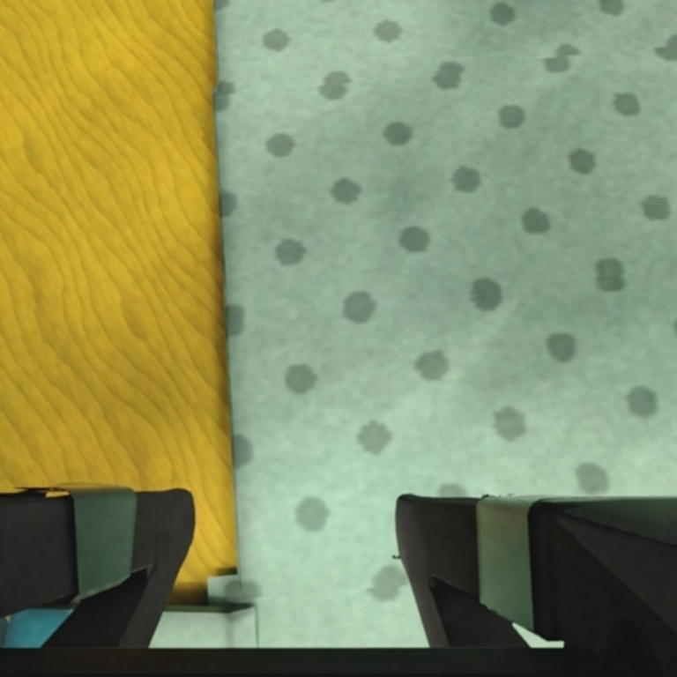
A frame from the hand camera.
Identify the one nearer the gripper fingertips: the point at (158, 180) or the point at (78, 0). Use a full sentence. Relative to the fingertips, the closer of the point at (158, 180) and the point at (78, 0) is the point at (158, 180).
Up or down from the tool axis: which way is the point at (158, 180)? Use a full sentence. To aim directly at the point at (158, 180), the end effector must shift, in its own frame, up.
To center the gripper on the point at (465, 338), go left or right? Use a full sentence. In the photo, the point at (465, 338) is found to the right of the gripper.
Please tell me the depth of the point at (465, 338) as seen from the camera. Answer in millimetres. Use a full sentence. From the viewpoint of this photo, the point at (465, 338) is 180 mm away.
